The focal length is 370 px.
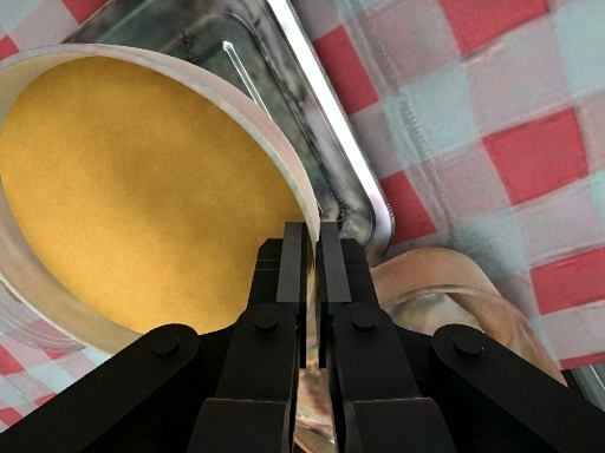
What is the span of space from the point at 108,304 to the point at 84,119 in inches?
2.95

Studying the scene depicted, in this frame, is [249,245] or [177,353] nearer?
[177,353]

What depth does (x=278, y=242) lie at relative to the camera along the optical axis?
0.106m

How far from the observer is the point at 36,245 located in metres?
0.137

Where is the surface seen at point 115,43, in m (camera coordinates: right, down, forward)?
(-0.093, -0.091, 0.182)

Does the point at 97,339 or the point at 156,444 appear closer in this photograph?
the point at 156,444

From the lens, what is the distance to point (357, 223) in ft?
0.685

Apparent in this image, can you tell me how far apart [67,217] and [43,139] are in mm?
27

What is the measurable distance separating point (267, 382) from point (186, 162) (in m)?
0.071

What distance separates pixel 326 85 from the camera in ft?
0.560

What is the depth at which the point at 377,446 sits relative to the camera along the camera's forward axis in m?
0.047

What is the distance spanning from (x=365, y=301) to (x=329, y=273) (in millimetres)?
11

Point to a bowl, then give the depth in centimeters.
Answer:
(201, 79), 8.6 centimeters

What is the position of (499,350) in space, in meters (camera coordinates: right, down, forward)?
(0.036, 0.023, 0.067)

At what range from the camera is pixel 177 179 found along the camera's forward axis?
0.365ft

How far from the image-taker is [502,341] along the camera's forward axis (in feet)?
0.784

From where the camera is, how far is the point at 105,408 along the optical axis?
0.057m
